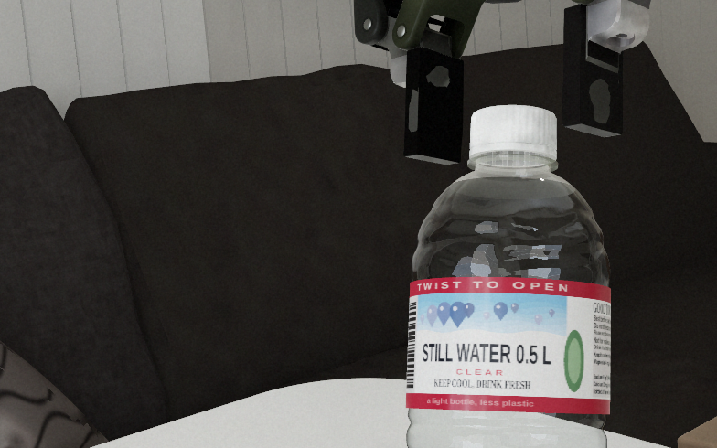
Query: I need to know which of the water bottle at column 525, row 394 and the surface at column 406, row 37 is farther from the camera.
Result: surface at column 406, row 37
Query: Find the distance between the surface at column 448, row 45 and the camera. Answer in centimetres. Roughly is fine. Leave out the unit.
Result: 42
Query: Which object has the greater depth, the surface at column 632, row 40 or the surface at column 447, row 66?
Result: surface at column 447, row 66
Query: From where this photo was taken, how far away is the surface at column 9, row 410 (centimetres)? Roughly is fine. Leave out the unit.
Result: 148
